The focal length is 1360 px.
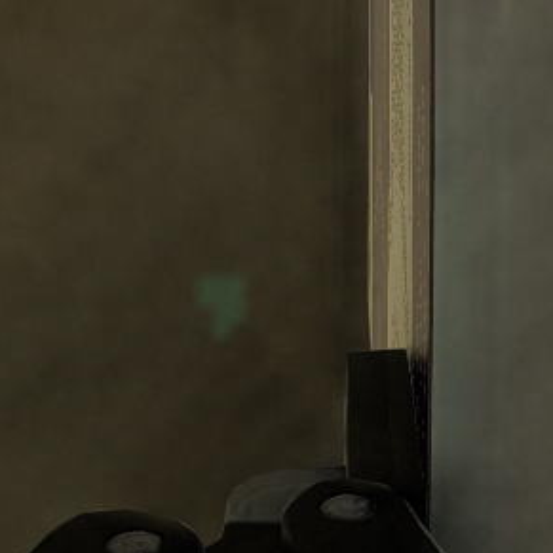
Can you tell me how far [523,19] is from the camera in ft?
0.370

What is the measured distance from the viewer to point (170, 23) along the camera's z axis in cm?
27.4

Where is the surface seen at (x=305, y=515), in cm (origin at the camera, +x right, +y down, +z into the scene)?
(0.2, 2.0, 11.9)

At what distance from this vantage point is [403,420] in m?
0.144

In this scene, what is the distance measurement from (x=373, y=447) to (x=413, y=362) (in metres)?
0.015

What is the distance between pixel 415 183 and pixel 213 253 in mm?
161

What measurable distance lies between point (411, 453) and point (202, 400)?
0.176m

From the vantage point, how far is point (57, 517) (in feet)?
0.953

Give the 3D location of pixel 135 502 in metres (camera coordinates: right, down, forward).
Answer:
(-0.031, 0.049, 0.305)

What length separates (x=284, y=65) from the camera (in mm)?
299

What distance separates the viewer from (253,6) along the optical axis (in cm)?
28.8

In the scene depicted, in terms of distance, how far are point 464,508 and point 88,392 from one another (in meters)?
0.165

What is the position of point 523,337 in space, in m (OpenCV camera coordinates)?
(0.023, 0.006, 0.124)

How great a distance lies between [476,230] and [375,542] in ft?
0.092

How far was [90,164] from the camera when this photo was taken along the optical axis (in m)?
0.271

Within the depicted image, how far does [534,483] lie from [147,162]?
16.4 centimetres

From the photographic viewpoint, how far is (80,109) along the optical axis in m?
0.265

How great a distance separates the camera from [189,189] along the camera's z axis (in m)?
0.290
